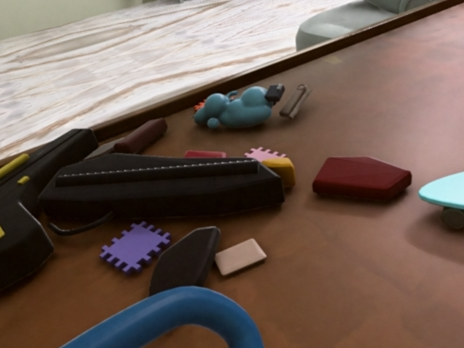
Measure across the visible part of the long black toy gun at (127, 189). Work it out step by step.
Real span ≈ 19.9 cm
Edges: (38, 201), (271, 170)
Apparent span = √((271 − 38)² + (201 − 170)²) = 235 px
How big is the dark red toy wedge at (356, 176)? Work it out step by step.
Real span ≈ 7.0 cm
Edges: (318, 172), (411, 182)
Apparent span = √((411 − 318)² + (182 − 172)²) = 94 px
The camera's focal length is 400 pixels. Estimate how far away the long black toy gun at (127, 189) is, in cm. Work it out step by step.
Distance from the camera = focal length × real span / apparent span = 400 × 19.9 / 235 = 33.9 cm
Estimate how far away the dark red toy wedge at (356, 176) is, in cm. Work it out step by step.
Distance from the camera = focal length × real span / apparent span = 400 × 7.0 / 94 = 29.8 cm
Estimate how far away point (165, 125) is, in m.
0.459
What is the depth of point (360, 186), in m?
0.303
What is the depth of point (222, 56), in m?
1.896
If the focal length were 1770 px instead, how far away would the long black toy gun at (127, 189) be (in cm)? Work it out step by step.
Distance from the camera = focal length × real span / apparent span = 1770 × 19.9 / 235 = 149.9 cm
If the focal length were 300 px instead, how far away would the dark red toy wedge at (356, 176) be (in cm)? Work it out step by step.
Distance from the camera = focal length × real span / apparent span = 300 × 7.0 / 94 = 22.3 cm
